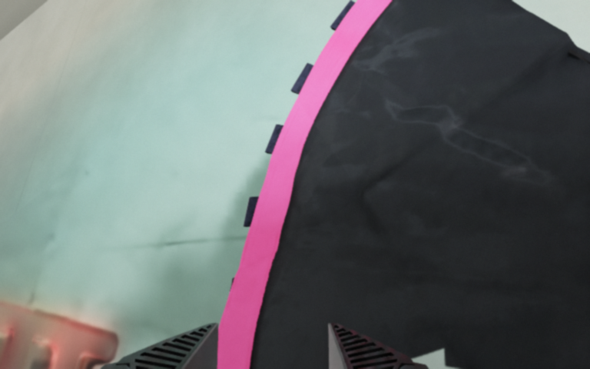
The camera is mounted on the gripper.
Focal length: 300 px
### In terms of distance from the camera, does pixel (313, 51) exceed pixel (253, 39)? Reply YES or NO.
NO.

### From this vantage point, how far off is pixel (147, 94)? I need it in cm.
About 146.1 cm.

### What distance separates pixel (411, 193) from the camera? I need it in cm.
About 23.7 cm.

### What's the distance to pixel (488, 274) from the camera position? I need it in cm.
About 18.9 cm.

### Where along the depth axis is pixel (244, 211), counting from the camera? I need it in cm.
About 95.3 cm.

